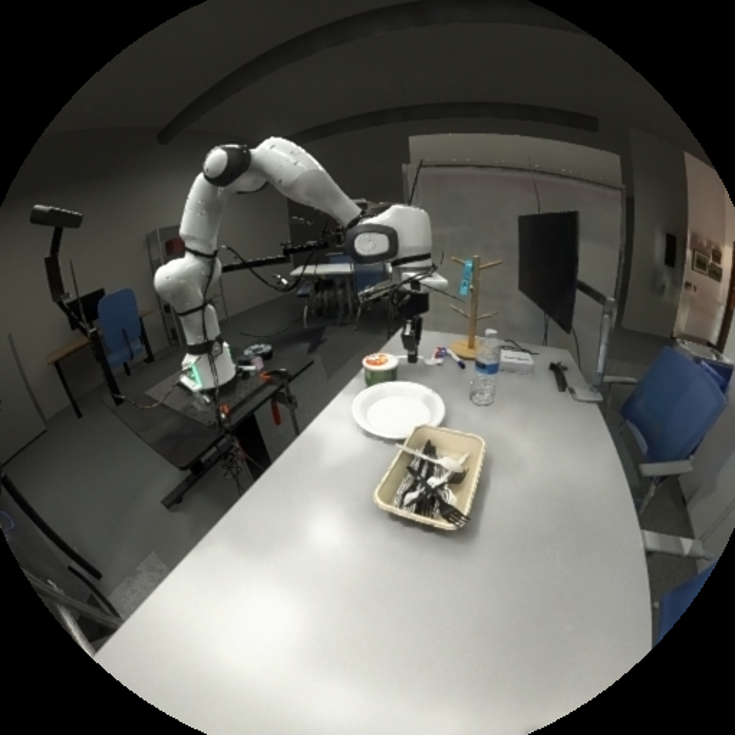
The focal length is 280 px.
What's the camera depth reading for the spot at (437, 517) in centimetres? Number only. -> 40.0
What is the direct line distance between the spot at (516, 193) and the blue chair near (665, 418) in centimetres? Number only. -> 132.7
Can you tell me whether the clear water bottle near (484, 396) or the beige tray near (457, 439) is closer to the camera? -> beige tray
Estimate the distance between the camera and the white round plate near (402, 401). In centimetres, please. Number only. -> 71.8
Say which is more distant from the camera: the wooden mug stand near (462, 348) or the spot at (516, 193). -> spot at (516, 193)
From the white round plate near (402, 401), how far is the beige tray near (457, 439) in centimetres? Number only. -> 22.1
